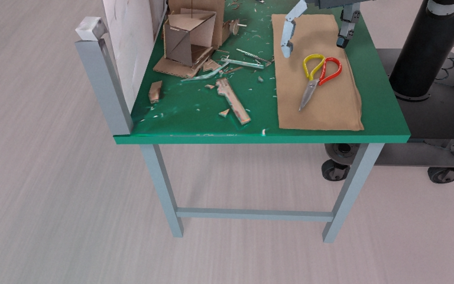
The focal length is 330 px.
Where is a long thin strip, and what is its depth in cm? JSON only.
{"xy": [252, 64], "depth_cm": 97.2}
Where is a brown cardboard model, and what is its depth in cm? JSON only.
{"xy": [195, 25], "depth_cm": 88.3}
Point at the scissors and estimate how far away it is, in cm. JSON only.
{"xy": [312, 86], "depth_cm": 88.9}
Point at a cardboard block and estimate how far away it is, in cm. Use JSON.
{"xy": [158, 86], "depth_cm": 92.3}
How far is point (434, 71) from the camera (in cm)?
123.3
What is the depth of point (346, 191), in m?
1.067
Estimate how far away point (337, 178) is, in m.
1.481
